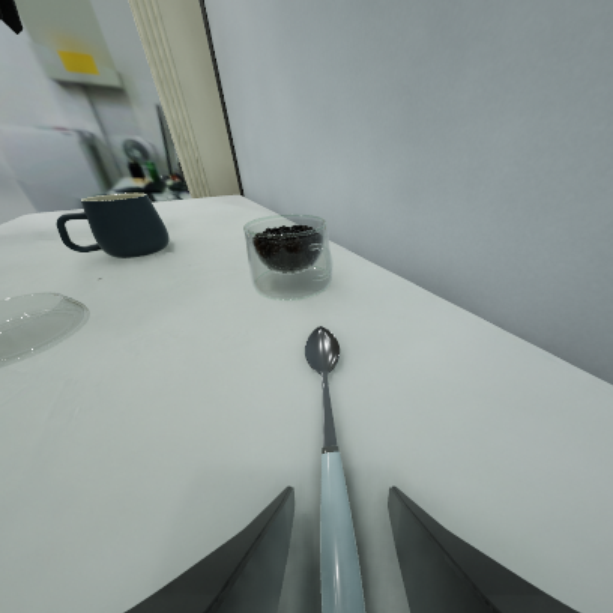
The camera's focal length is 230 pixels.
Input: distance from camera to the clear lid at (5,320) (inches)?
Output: about 10.7 in
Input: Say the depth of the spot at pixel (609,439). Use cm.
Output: about 10.6 cm
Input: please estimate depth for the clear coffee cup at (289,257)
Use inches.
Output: about 9.0 in
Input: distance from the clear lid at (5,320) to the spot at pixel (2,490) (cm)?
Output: about 20.8 cm
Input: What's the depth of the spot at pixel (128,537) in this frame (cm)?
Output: about 11.4 cm
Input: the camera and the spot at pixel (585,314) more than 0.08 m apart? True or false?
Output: true
